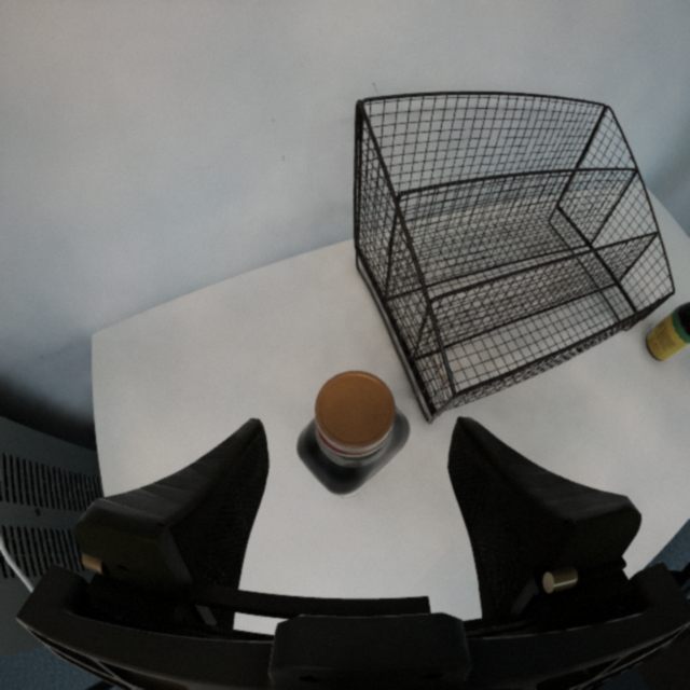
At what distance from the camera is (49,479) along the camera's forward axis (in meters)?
0.41

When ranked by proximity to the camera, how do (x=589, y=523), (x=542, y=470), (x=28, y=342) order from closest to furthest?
1. (x=589, y=523)
2. (x=542, y=470)
3. (x=28, y=342)

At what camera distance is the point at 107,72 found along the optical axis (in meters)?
0.18

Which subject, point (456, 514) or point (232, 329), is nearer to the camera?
point (456, 514)

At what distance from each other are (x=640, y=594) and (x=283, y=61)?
14.74 inches

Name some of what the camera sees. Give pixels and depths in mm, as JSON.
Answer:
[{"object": "black wire rack", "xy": [360, 120], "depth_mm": 265}, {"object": "seasoning bottle", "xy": [676, 326], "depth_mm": 334}]

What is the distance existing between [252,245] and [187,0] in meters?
0.30

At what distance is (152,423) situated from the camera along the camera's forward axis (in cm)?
37.6

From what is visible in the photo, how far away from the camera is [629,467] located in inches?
13.18

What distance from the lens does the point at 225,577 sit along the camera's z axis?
0.244 feet

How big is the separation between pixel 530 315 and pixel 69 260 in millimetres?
541

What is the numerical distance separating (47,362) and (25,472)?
18.2 cm

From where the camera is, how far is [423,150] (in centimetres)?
38.1

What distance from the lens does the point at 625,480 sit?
0.33 metres

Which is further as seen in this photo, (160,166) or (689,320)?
(689,320)

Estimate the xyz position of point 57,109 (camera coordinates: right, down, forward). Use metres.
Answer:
(-0.238, -0.195, 0.176)

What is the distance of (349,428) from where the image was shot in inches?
5.22

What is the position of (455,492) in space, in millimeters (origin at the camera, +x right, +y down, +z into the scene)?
(38, 51, 110)
